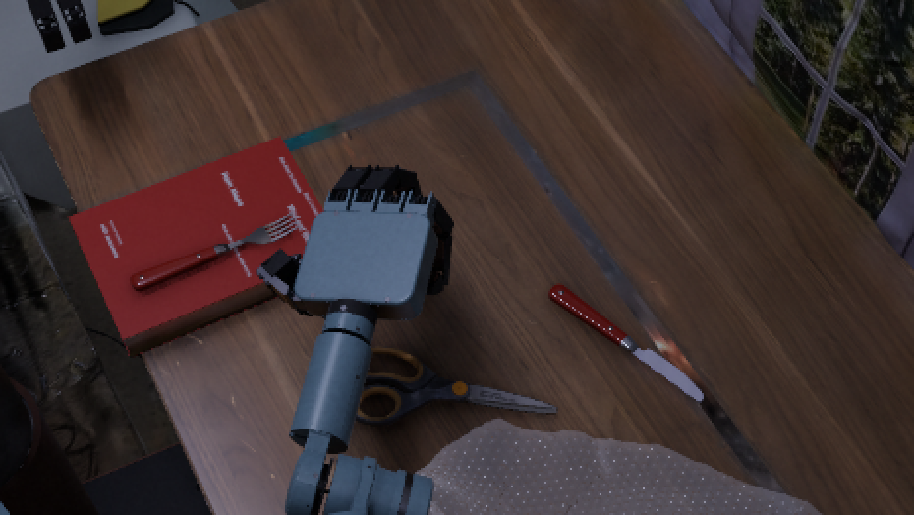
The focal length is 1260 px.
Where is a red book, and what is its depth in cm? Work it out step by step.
Location: (260, 199)
Edge pixels: (100, 287), (316, 198)
Size in pixels = √((316 - 100)² + (287 - 198)²) = 234 px
True size ≈ 23.5 cm
Distance = focal length · true size / size in pixels = 1260 · 23.5 / 234 = 126.5 cm
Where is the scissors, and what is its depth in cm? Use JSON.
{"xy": [427, 388], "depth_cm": 121.3}
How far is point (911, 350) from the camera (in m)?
1.236
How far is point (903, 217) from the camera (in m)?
1.256
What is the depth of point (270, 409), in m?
1.211
